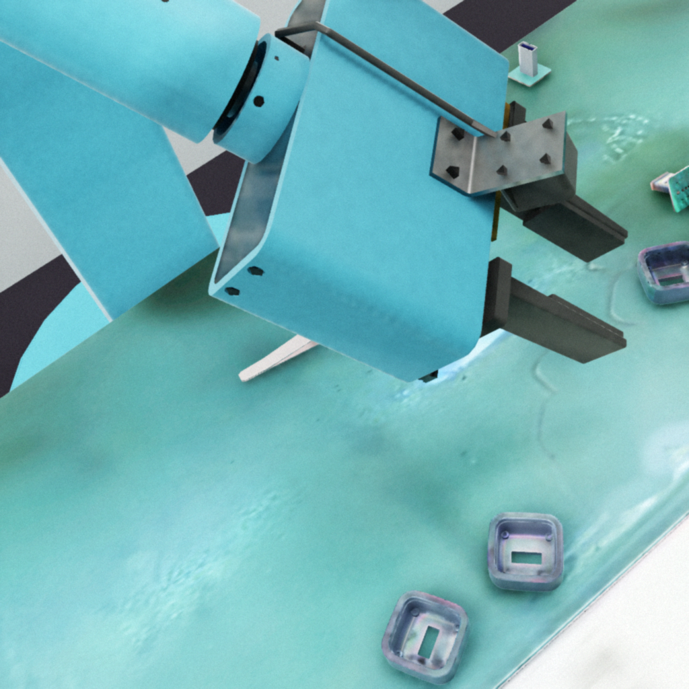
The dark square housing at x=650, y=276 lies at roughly 42.1 cm from the camera.
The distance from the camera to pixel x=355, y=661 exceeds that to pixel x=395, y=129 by 6.2 cm.
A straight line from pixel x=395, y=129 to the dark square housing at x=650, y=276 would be 19.7 cm long.
